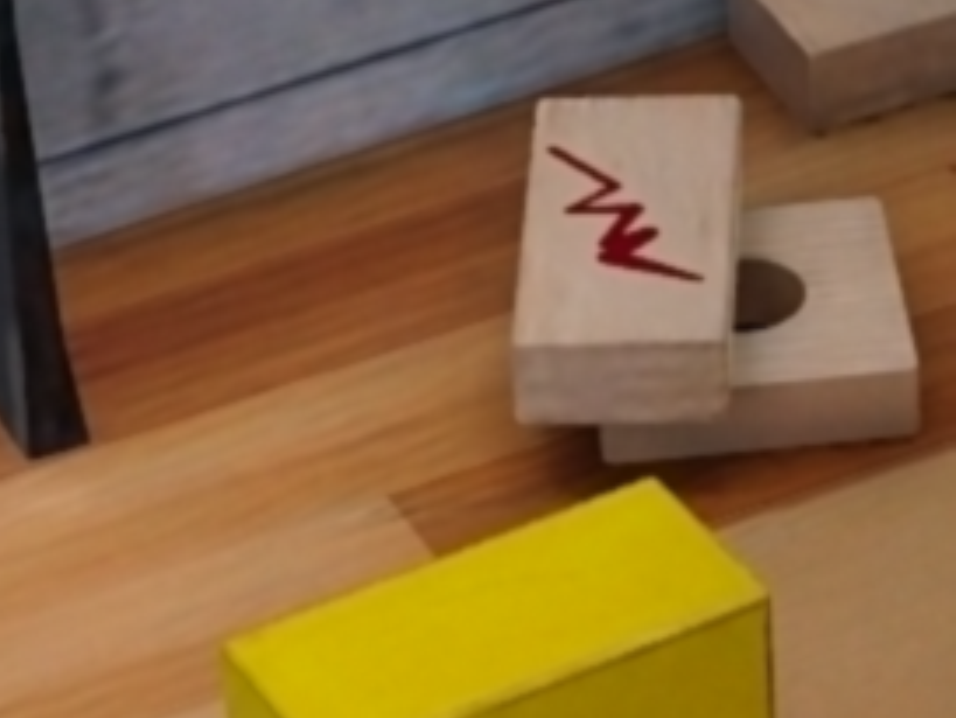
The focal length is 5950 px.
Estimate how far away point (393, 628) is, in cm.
70.7
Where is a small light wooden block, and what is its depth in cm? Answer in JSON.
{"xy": [877, 26], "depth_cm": 88.0}
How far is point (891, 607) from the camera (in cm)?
79.5
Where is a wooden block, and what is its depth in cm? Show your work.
Pixel: (632, 281)
Endpoints: (519, 259), (738, 259)
Size in pixels = 738 − 519 = 219 px
Actual size ≈ 3.0 cm
Depth = focal length × actual size ÷ size in pixels = 5950 × 3.0 ÷ 219 = 81.5 cm
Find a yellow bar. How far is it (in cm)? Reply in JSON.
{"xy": [481, 712], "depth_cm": 69.4}
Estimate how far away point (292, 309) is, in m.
0.864
